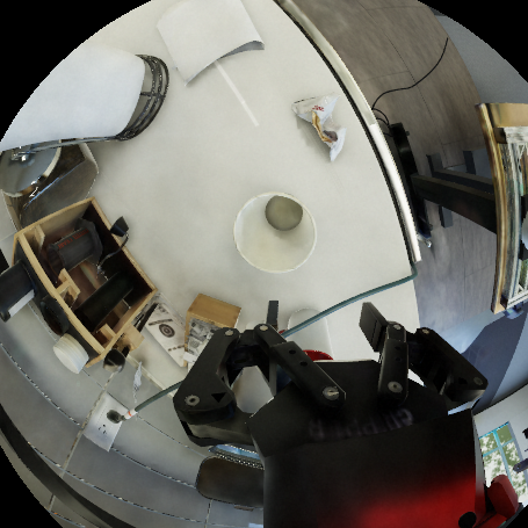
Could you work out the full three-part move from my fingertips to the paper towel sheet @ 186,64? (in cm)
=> left 17.1 cm / up 32.4 cm / forward 14.3 cm
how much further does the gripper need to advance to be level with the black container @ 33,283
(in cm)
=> roughly 3.0 cm
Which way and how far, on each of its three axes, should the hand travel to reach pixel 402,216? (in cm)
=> right 19.2 cm / up 7.4 cm / forward 22.2 cm
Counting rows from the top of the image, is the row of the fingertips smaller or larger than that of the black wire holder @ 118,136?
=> larger
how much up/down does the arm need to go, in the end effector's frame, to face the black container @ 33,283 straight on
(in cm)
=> up 2.0 cm
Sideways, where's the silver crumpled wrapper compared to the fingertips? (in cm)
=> right 1.7 cm
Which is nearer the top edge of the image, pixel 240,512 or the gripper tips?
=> the gripper tips
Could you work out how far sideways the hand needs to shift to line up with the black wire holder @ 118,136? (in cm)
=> left 29.1 cm
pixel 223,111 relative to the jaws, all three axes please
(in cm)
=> left 11.2 cm / up 22.9 cm / forward 16.6 cm
